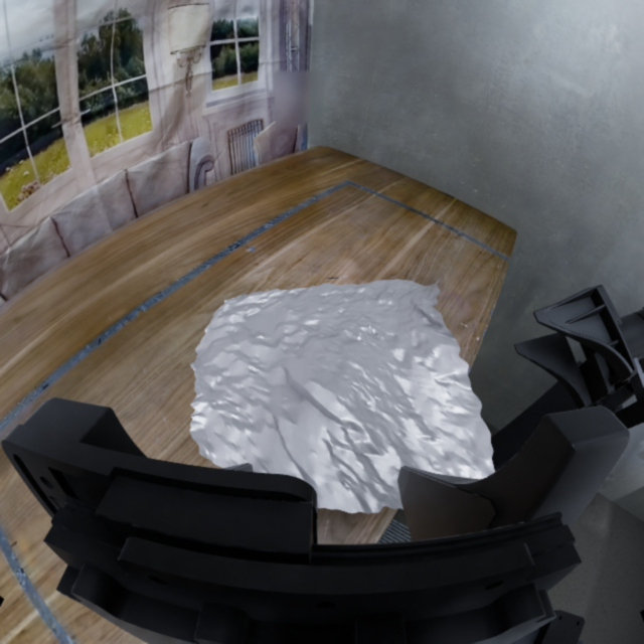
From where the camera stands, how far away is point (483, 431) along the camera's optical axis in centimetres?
25.2

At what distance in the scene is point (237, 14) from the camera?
0.526 metres

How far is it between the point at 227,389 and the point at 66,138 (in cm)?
55.0

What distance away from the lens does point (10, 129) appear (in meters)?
0.268

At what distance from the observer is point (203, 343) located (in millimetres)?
329

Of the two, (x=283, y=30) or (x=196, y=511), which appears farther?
(x=283, y=30)

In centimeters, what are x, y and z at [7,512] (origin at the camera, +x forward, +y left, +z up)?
(21.7, 39.4, -23.9)

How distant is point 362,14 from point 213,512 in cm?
116.7

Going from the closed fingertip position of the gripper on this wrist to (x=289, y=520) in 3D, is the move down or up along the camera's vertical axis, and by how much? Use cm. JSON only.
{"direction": "up", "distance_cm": 5.2}

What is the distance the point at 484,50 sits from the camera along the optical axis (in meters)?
0.576

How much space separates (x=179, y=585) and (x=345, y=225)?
707 millimetres

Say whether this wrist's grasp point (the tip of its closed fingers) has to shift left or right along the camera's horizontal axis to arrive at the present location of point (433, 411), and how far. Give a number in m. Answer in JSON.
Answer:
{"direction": "right", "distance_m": 0.099}

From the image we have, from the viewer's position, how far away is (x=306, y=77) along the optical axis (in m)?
0.819

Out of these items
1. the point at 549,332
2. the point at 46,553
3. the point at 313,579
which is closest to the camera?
the point at 313,579

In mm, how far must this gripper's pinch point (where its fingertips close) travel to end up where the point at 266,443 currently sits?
118

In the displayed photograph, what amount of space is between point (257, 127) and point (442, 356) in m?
0.854

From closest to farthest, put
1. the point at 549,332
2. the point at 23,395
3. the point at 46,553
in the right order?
the point at 46,553
the point at 23,395
the point at 549,332

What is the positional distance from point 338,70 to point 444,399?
3.493 ft

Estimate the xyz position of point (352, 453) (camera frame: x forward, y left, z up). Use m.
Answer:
(0.249, -0.025, -0.107)

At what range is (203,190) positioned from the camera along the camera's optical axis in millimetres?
737

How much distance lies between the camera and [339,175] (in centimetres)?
87.8

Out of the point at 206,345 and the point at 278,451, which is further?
the point at 206,345

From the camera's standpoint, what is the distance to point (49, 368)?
364 mm

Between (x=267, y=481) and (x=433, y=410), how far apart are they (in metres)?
0.270

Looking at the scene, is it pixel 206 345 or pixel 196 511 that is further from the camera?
pixel 206 345

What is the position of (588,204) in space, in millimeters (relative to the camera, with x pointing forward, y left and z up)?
(647, -737, 325)

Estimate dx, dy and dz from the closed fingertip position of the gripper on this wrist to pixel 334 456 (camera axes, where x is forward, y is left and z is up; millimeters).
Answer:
(97, -8, -33)
